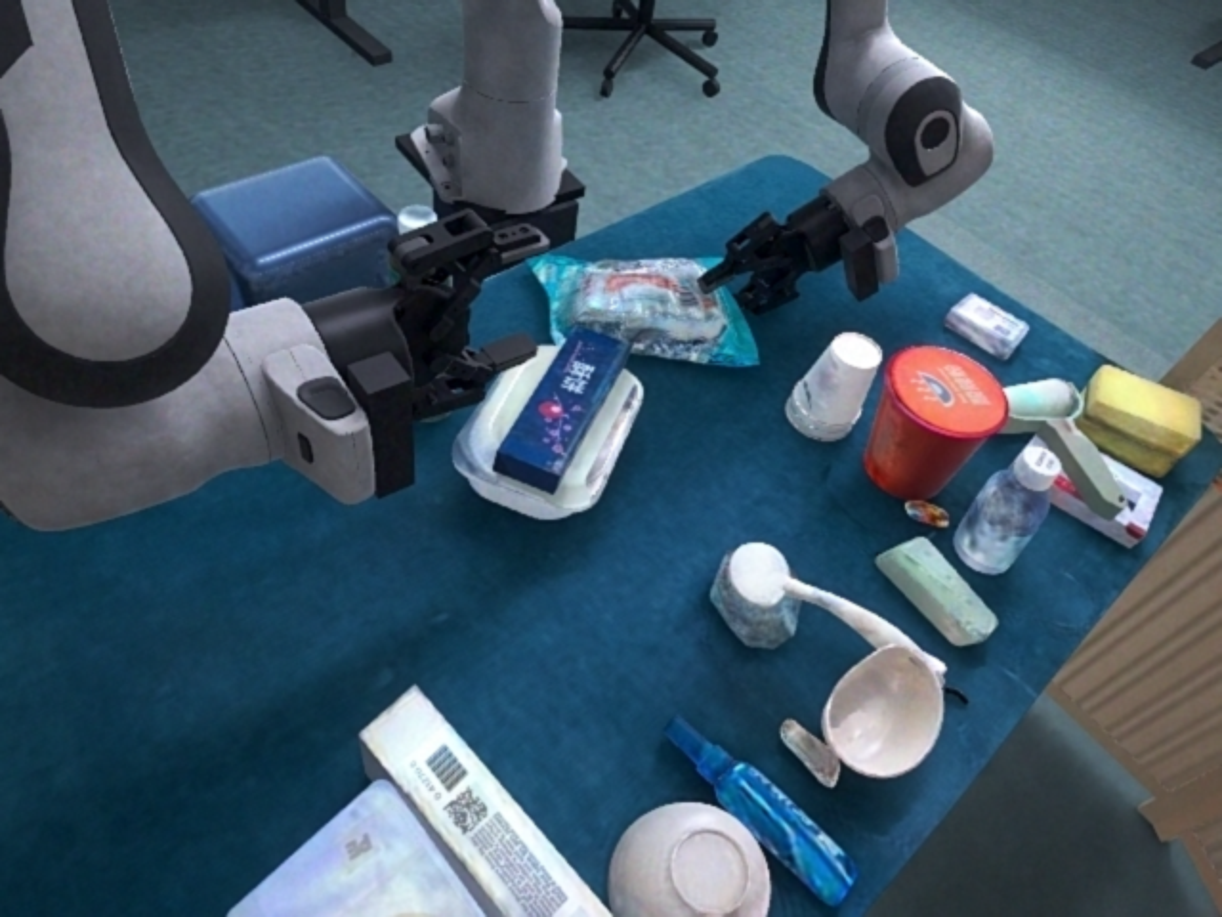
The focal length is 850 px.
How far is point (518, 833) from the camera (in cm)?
54.8
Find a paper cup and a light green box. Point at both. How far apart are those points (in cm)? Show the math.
Paper cup: pixel (854, 362), depth ≈ 83.8 cm
Light green box: pixel (934, 579), depth ≈ 77.0 cm
Gap across the image ≈ 21.2 cm
Depth gap = 83.8 − 77.0 = 6.8 cm
Distance = √(gap across the image² + depth gap²) = √(21.2² + 6.8²) = 22.3 cm
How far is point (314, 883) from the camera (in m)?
0.494
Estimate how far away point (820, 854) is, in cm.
61.8
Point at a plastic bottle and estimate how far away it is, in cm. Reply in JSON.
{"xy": [984, 532], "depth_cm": 78.8}
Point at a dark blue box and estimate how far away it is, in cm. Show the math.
Location: (600, 356)
Opposite edges: (533, 391), (592, 424)
Size in pixels = √((592 − 533)² + (424 − 391)²) = 68 px
Real size ≈ 6.2 cm
Distance from the camera = focal length × real size / size in pixels = 850 × 6.2 / 68 = 77.5 cm
